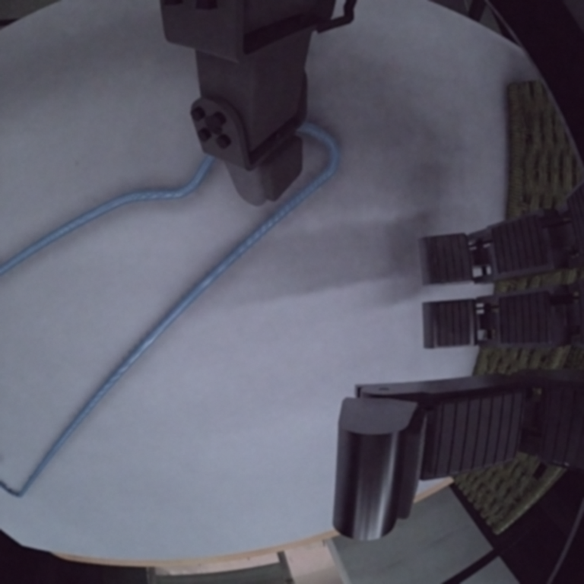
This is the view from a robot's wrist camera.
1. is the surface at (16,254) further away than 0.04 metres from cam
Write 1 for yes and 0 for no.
1
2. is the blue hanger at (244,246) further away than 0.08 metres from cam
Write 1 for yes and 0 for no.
1
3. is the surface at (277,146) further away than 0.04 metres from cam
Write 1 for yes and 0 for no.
1
